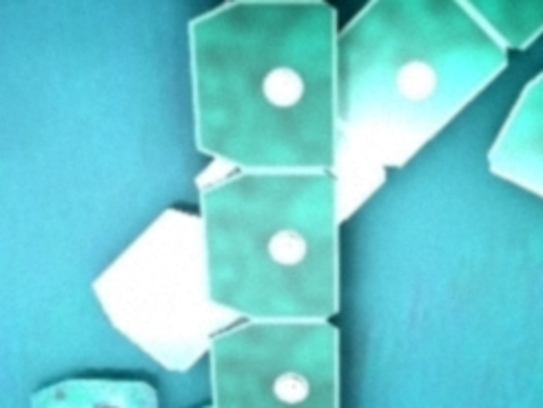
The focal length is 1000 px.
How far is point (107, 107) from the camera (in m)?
0.175
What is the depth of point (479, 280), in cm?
18.8
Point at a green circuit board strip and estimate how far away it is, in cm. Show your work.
Pixel: (260, 116)
Opposite edges: (201, 210), (338, 210)
Size in the image = 338 - 201 = 137 px
Actual size: about 2.4 cm
Distance from the camera = focal length * actual size / size in the image = 1000 * 2.4 / 137 = 17.5 cm
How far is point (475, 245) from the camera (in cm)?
18.6
